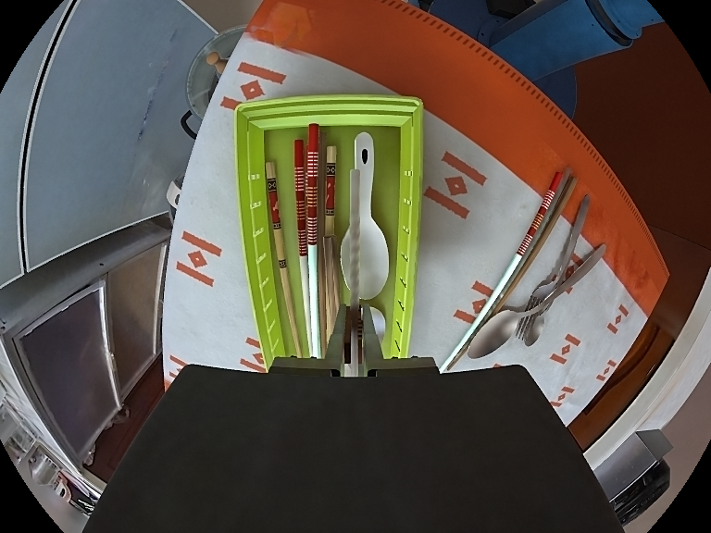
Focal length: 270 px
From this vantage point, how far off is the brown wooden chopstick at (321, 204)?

Depth: 0.195 m.

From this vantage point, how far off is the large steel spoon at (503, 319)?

Depth: 0.246 m.

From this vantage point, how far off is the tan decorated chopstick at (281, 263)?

Depth: 0.211 m.

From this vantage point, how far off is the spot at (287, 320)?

Depth: 0.237 m.

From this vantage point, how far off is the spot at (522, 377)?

Depth: 0.077 m.

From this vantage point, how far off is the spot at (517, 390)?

Depth: 0.072 m.

